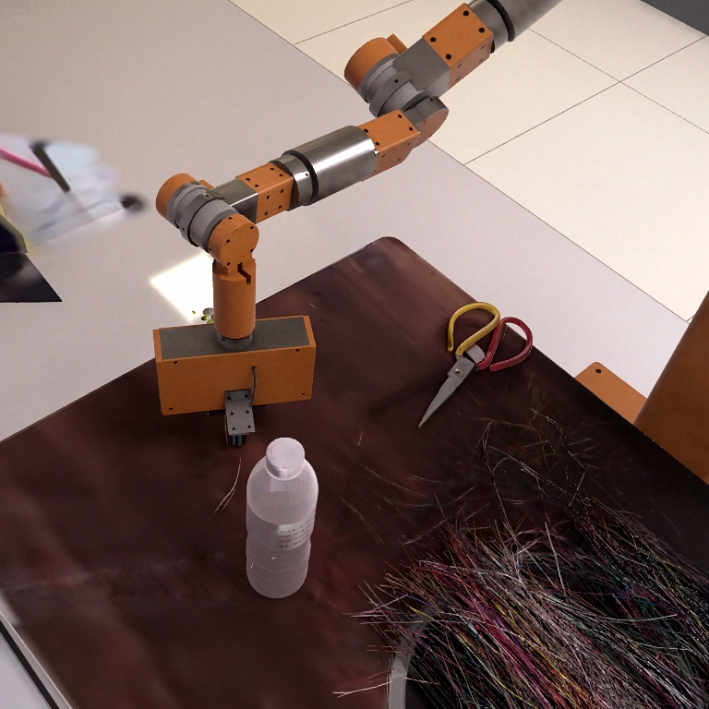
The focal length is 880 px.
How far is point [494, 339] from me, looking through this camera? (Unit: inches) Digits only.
44.9
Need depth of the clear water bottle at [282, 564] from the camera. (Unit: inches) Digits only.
32.7
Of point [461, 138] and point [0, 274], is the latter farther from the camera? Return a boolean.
false
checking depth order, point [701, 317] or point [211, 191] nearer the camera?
point [211, 191]
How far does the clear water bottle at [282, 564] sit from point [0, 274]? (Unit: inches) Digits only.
62.5
